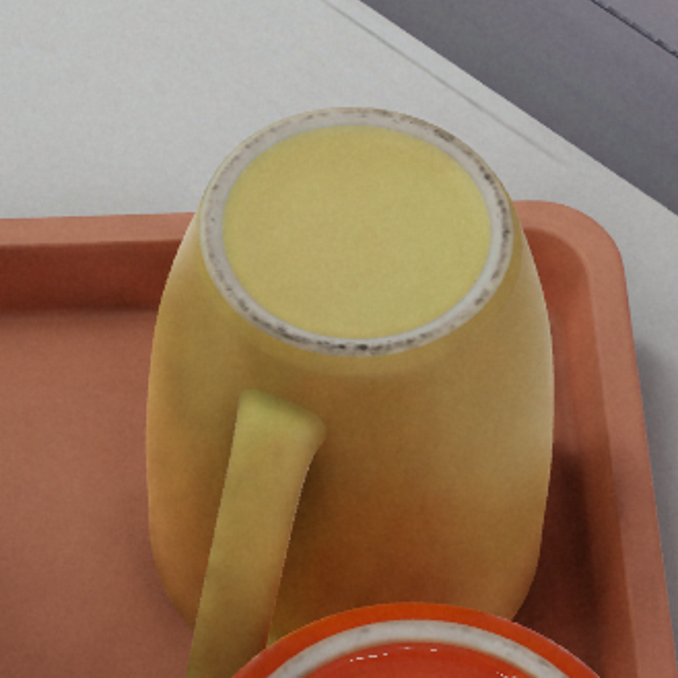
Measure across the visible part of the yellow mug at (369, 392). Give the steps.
Actual span ≈ 7.5 cm
Opposite edges: (148, 392), (553, 392)
Span in pixels = 553 − 148 = 405 px
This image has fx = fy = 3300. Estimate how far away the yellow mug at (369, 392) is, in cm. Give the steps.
Depth = focal length × actual span / span in pixels = 3300 × 7.5 / 405 = 61.1 cm
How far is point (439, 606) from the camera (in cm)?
57.1
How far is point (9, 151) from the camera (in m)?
0.76
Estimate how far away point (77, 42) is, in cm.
77.6
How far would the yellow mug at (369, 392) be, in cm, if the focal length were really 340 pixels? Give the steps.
Depth = focal length × actual span / span in pixels = 340 × 7.5 / 405 = 6.3 cm
